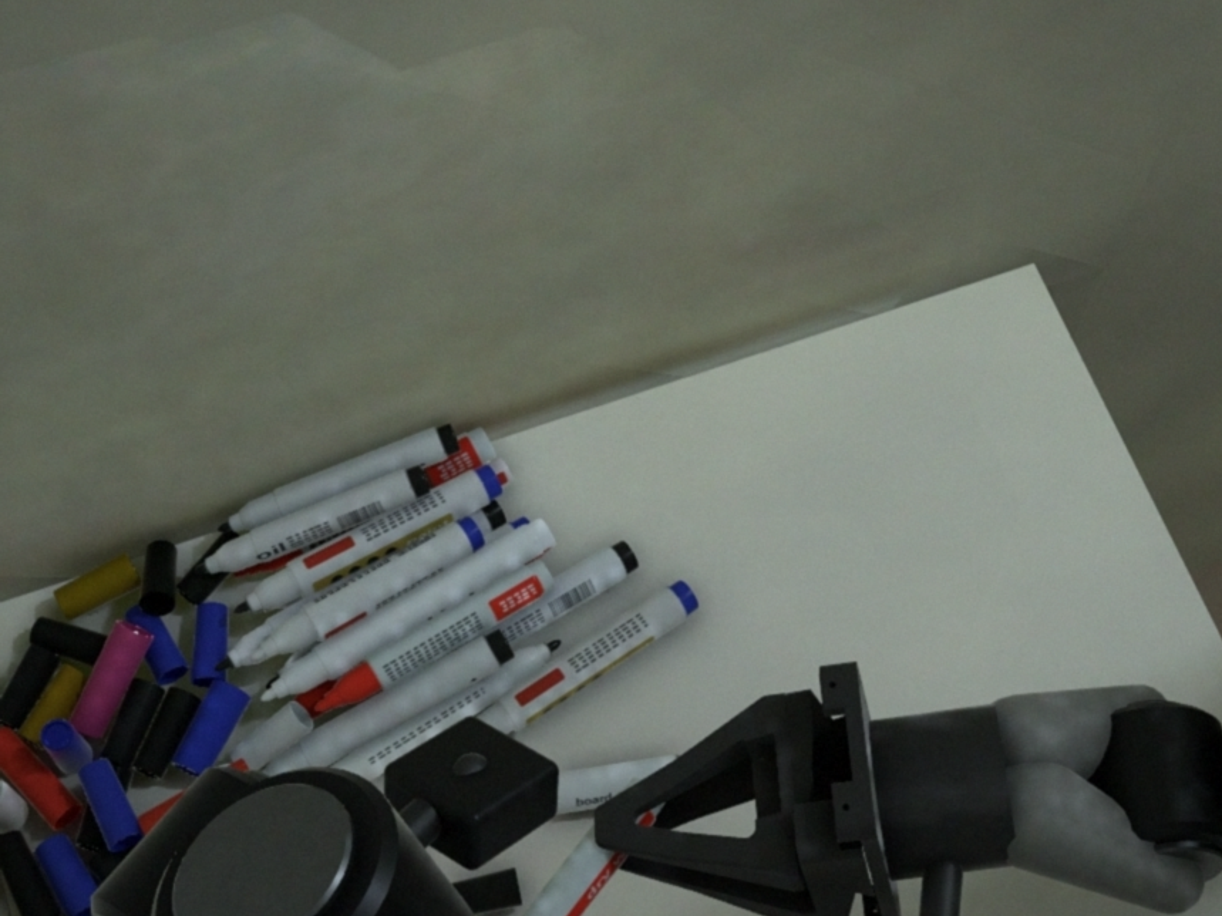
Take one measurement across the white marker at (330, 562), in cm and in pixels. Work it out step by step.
Physical size ≈ 13.2 cm
Endpoints: (233, 612), (497, 477)
Size in the image = √((497 − 233)² + (612 − 477)²) = 297 px
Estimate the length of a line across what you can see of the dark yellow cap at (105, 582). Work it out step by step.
Physical size ≈ 3.6 cm
Endpoints: (59, 606), (134, 568)
Size in the image = √((134 − 59)² + (606 − 568)²) = 84 px
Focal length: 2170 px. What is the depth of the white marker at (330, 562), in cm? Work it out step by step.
Depth = focal length × physical size ÷ size in the image = 2170 × 13.2 ÷ 297 = 96.4 cm
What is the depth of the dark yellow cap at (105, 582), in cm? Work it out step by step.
Depth = focal length × physical size ÷ size in the image = 2170 × 3.6 ÷ 84 = 93.0 cm
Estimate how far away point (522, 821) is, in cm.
69.3
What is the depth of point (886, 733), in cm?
75.8
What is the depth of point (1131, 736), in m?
0.770
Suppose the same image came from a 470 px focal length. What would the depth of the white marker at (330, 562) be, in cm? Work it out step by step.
Depth = focal length × physical size ÷ size in the image = 470 × 13.2 ÷ 297 = 20.9 cm
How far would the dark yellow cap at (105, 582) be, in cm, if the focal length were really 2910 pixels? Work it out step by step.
Depth = focal length × physical size ÷ size in the image = 2910 × 3.6 ÷ 84 = 124.7 cm
